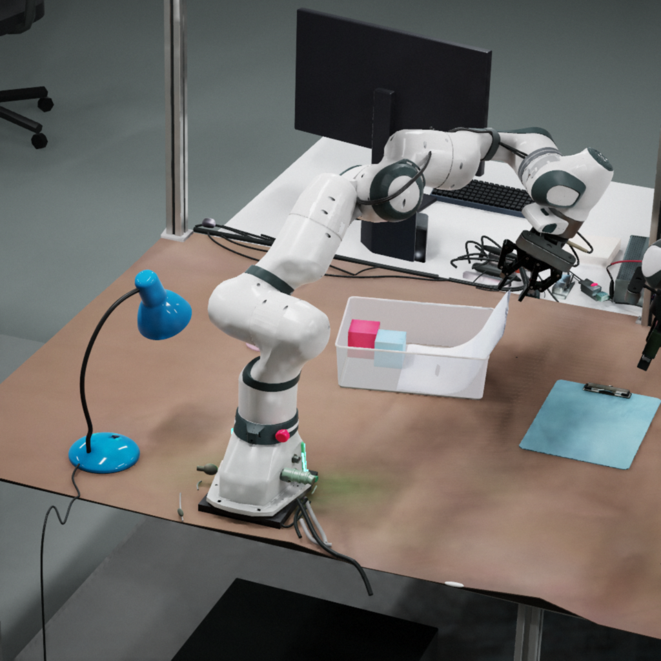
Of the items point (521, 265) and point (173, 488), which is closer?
point (173, 488)

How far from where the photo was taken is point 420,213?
5.007m

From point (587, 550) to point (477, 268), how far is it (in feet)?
3.875

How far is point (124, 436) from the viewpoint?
13.600 feet

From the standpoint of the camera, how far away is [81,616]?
468.0 cm

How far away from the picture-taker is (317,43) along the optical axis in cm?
519.1

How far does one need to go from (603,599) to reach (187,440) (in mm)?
936

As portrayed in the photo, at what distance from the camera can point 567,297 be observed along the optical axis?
15.789 ft

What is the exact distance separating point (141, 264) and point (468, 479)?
1.176 metres

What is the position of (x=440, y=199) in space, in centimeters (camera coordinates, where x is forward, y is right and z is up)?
(527.5, 27.8, 33.0)

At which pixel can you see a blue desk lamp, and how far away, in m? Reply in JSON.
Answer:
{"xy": [164, 320], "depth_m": 4.024}

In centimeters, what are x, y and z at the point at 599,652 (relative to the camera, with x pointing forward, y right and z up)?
(461.0, 59.3, -71.0)

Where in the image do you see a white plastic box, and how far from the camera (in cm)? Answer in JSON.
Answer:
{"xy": [447, 381], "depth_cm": 433.9}

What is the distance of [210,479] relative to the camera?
159.24 inches

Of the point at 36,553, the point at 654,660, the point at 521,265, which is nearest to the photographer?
the point at 521,265

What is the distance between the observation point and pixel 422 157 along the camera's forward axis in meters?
3.954

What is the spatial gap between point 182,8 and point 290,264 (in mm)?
1147

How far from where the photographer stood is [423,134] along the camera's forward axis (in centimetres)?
397.3
